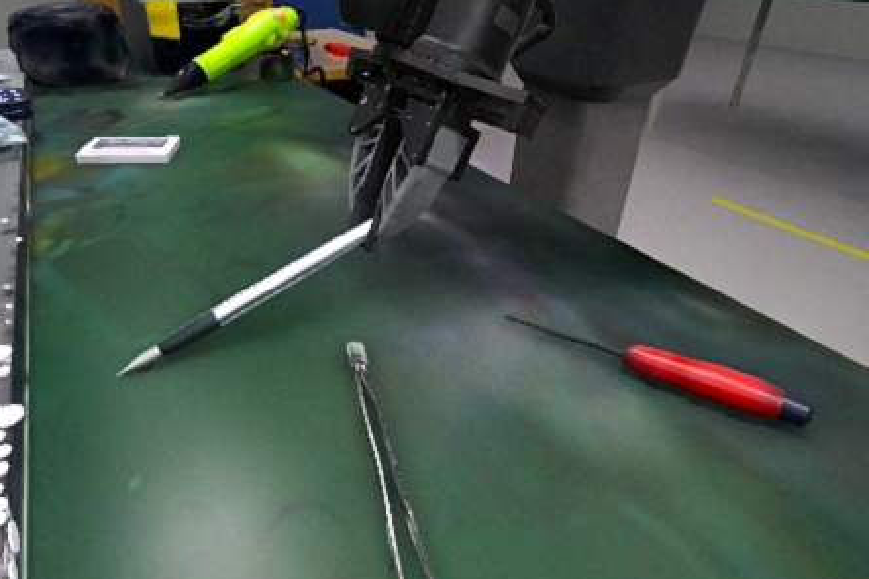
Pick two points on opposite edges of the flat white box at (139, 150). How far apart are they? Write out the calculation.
Real span ≈ 8.9 cm
Edge pixels: (80, 150), (176, 150)
Apparent span = 176 − 80 = 96 px
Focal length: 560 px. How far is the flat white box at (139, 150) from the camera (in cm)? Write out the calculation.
Depth = focal length × real span / apparent span = 560 × 8.9 / 96 = 51.9 cm
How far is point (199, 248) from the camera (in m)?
0.389
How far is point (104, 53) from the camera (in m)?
0.747
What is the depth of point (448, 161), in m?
0.308
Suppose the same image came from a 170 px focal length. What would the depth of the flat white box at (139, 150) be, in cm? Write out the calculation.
Depth = focal length × real span / apparent span = 170 × 8.9 / 96 = 15.8 cm
